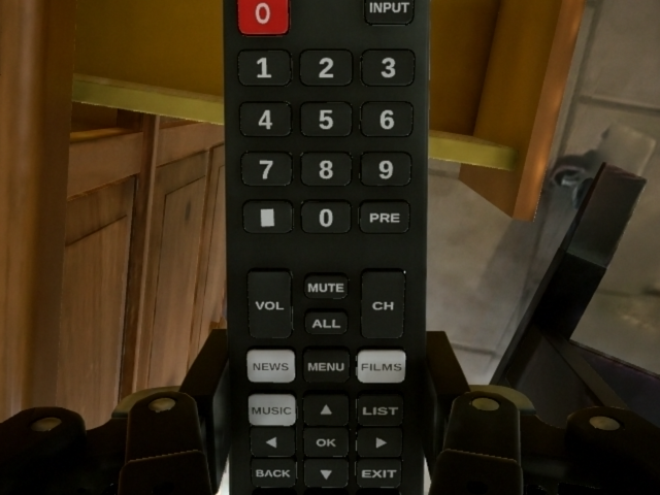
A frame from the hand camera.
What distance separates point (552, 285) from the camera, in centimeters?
96.5 cm
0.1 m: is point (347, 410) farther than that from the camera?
Yes
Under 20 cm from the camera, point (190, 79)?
No
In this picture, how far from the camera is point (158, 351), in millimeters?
580 mm
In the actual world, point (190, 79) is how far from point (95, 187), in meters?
0.099 m
